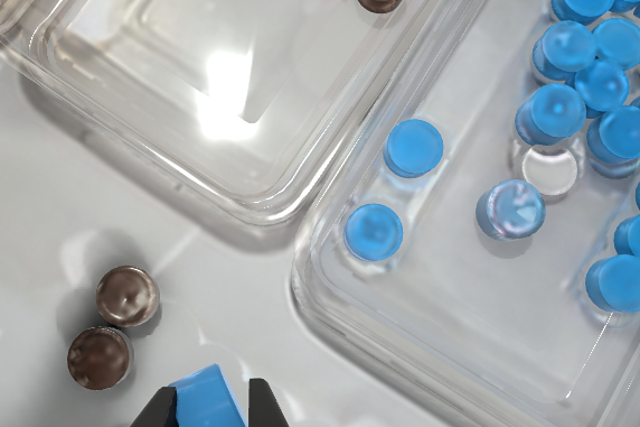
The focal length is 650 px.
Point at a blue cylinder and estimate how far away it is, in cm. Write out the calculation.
Pixel: (624, 295)
Endpoints: (620, 254), (620, 312)
Span in the image = 312 - 254 = 58 px
Real span ≈ 1.9 cm
Depth = focal length * real span / span in the image = 650 * 1.9 / 58 = 21.3 cm
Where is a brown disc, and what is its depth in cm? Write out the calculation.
Pixel: (87, 361)
Endpoints: (69, 373), (130, 342)
Span in the image = sqrt((130 - 69)^2 + (373 - 342)^2) = 68 px
Real span ≈ 2.1 cm
Depth = focal length * real span / span in the image = 650 * 2.1 / 68 = 20.1 cm
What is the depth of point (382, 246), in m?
0.212
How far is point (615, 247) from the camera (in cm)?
21.9
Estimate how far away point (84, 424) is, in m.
0.214
